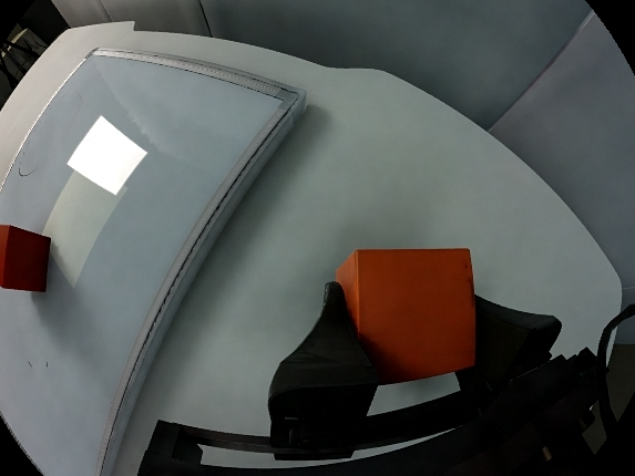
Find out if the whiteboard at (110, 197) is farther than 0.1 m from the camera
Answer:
yes
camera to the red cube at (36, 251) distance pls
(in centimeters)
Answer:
10.9 cm
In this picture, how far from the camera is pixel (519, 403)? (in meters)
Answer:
0.025 m
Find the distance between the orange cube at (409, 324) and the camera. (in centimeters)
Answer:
8.0 cm
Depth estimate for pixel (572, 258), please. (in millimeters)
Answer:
167 mm
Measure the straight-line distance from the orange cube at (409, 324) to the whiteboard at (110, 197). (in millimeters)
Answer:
208 mm
